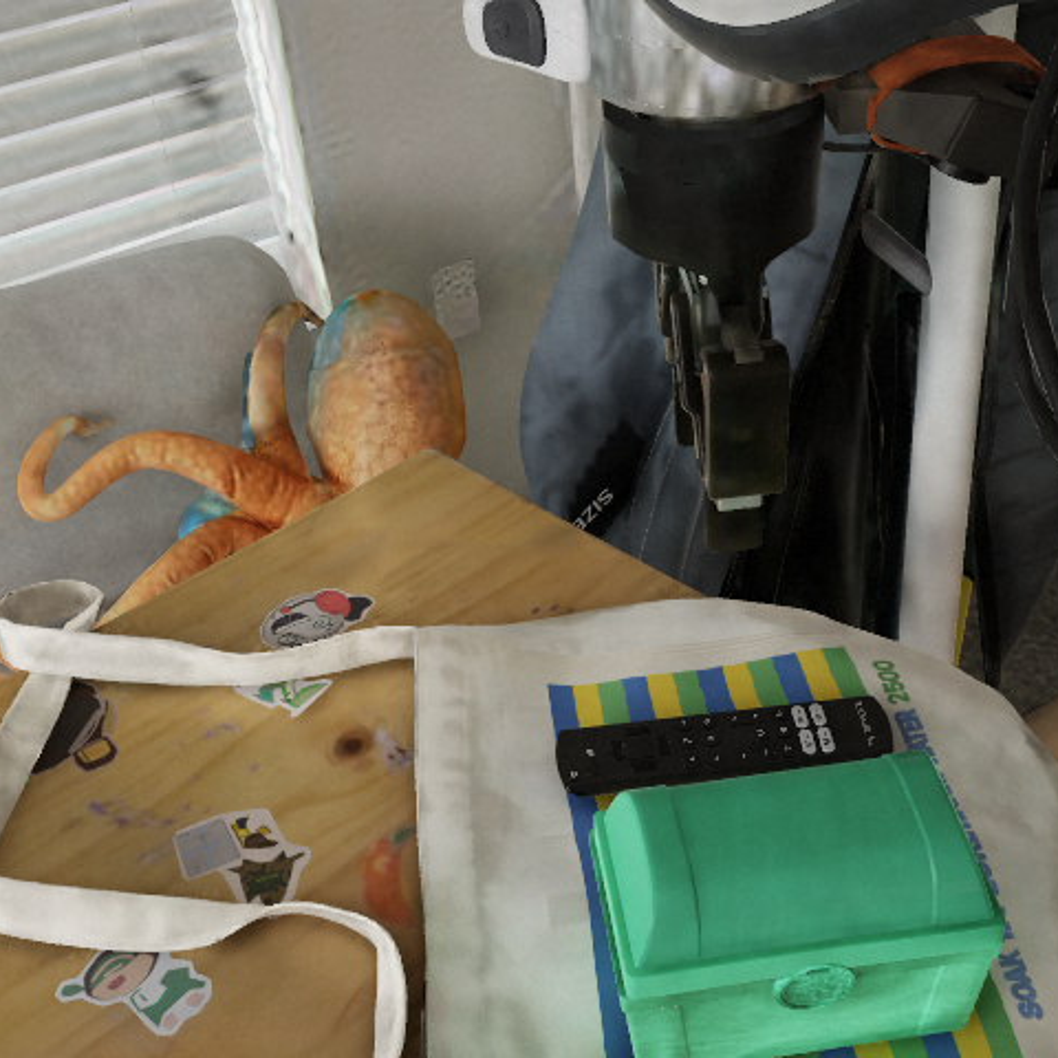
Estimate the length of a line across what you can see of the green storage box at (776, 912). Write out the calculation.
Physical span ≈ 13.3 cm
Edge pixels: (608, 936), (989, 882)
Span in the image = √((989 - 608)² + (936 - 882)²) = 385 px
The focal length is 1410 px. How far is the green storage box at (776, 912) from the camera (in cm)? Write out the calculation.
Distance = focal length · physical span / span in the image = 1410 · 13.3 / 385 = 48.7 cm
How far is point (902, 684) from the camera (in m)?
0.695
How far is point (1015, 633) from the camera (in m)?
1.064
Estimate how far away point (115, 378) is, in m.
1.570
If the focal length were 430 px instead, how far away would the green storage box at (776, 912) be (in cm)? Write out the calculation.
Distance = focal length · physical span / span in the image = 430 · 13.3 / 385 = 14.9 cm
